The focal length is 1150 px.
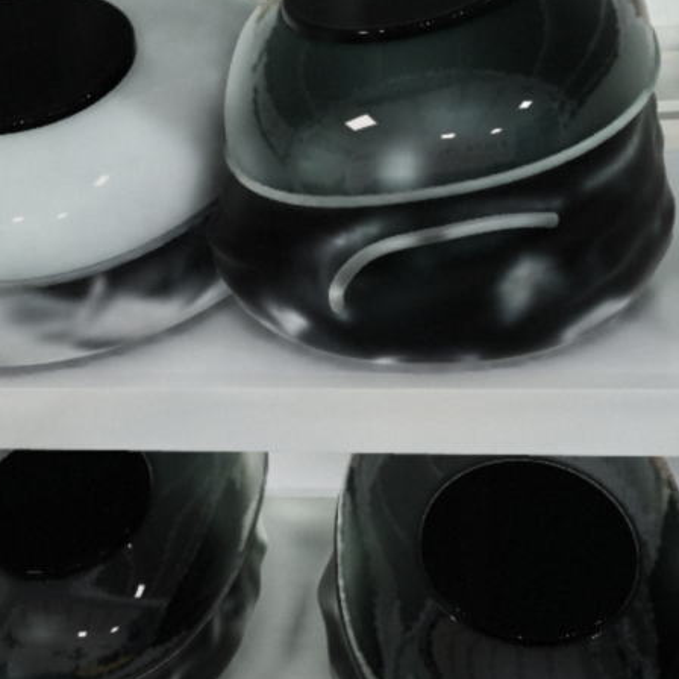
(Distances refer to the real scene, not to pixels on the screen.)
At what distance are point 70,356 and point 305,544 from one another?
63.5 cm

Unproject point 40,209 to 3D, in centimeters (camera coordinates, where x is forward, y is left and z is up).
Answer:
(75.1, 19.8, 8.6)

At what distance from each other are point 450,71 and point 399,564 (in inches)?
17.67

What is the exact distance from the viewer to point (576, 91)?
2.296 ft

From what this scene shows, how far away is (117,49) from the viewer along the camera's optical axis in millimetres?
813

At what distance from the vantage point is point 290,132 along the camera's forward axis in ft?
2.36

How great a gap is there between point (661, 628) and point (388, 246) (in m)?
0.44

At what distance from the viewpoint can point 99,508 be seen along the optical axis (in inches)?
42.02

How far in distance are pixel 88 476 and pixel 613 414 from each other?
0.56 metres

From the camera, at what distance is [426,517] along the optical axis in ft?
3.22

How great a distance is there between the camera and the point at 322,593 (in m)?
1.14

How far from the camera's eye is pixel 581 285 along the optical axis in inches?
28.72

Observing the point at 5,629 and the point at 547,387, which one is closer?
the point at 547,387

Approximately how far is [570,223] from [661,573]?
0.38m

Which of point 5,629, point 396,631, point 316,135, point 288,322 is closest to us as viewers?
point 316,135

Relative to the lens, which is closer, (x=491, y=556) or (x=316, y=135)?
(x=316, y=135)

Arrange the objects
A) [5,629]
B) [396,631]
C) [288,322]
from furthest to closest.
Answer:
[5,629]
[396,631]
[288,322]

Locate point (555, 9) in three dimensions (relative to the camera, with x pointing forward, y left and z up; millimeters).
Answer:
(725, -136, 208)

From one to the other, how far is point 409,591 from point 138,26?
498 millimetres

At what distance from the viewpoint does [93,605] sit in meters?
1.02

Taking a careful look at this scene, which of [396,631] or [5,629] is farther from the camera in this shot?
[5,629]

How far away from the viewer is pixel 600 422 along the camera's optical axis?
723 millimetres

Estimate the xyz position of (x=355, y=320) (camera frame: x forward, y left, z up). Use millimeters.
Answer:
(728, -10, 12)
